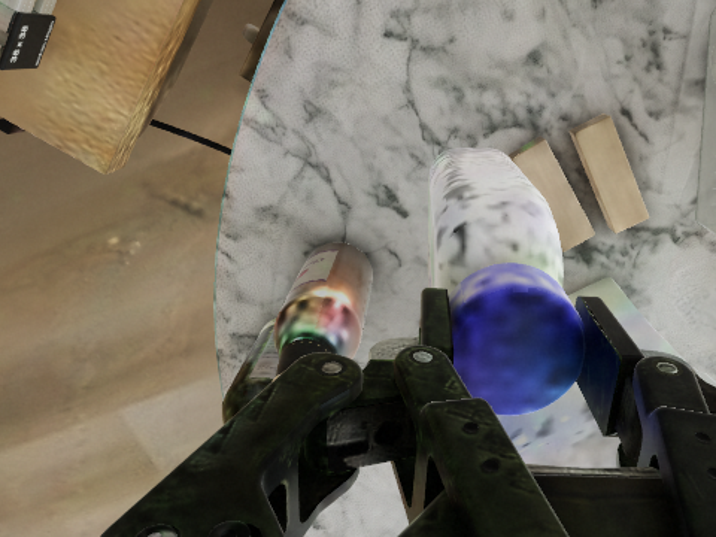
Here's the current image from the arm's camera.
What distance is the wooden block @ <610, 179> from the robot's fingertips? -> 24.5cm.
